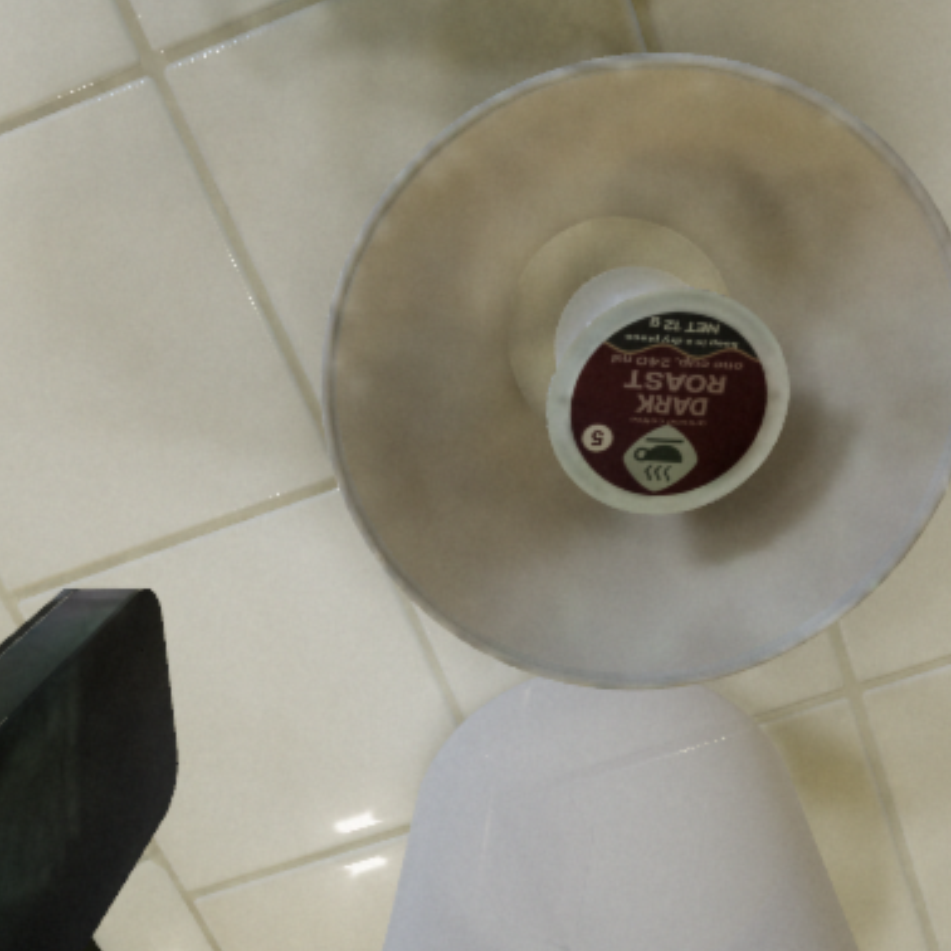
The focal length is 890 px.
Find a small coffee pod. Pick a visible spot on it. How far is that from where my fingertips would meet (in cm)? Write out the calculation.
Where the fingertips would meet: pixel (628, 615), depth: about 9.2 cm
Small coffee pod: pixel (645, 431), depth: about 18.2 cm
Forward = object depth - fingertip depth = 18.2 - 9.2 = 9.0 cm
Right of the fingertips: about 1.1 cm
Down from the fingertips: about -1.7 cm
Distance = sqrt(forward^2 + right^2 + down^2) = sqrt(9.0^2 + 1.1^2 + (-1.7)^2) = 9.2 cm
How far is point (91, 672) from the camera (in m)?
0.067
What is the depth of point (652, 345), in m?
0.175
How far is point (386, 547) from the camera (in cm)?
18.2
